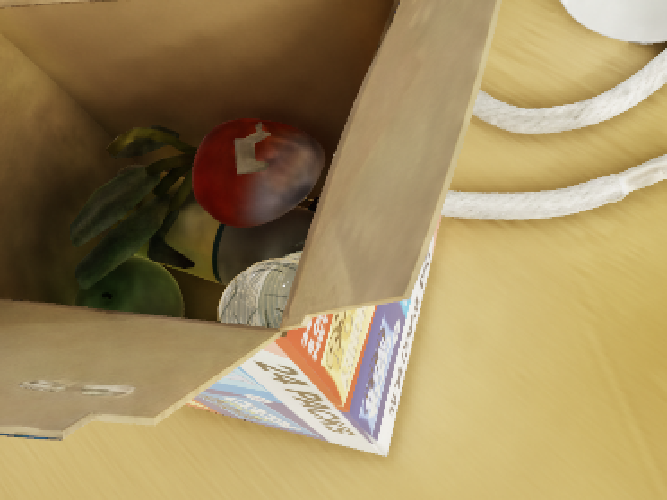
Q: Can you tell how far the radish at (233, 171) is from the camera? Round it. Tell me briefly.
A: Somewhere near 42 centimeters.
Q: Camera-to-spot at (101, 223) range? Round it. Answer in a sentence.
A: It's about 46 centimeters away.
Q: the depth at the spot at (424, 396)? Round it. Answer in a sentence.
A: It's about 48 centimeters away.
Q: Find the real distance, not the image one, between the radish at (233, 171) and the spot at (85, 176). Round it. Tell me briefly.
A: Just about 14 centimeters.
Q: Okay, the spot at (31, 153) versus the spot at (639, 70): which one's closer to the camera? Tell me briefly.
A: Going with the spot at (31, 153).
